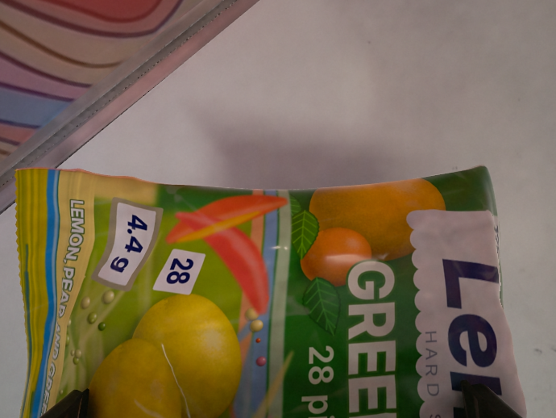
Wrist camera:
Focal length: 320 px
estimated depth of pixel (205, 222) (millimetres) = 86
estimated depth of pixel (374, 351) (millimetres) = 74
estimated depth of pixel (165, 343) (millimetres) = 73
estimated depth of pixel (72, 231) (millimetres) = 91
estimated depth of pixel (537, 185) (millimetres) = 184
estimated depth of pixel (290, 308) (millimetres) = 76
